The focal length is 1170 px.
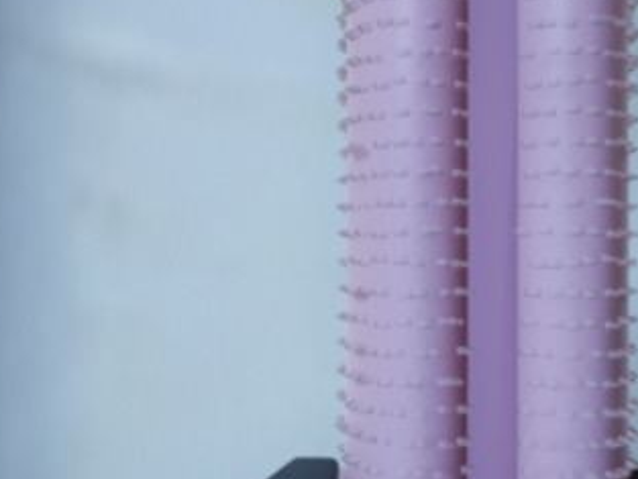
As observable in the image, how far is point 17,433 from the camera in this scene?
0.161m

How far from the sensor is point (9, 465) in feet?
0.525

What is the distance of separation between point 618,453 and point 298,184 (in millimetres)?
82

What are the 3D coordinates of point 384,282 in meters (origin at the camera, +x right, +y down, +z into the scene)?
(0.005, 0.003, 0.094)

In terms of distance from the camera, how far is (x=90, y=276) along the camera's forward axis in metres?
0.164

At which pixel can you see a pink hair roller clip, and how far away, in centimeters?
[469, 104], 9.5 centimeters

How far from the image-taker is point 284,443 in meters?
0.161

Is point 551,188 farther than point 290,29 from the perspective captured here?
No

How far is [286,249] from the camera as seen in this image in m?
0.166

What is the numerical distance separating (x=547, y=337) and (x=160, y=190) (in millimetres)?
85

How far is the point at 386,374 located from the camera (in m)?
0.093

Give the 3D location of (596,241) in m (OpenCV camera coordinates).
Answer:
(0.022, 0.000, 0.092)

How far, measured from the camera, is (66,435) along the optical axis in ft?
0.527

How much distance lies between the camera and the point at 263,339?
164mm

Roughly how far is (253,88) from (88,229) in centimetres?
3.1

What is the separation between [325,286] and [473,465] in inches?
2.82

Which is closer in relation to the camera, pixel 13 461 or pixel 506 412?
pixel 506 412

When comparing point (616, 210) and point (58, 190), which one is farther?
point (58, 190)
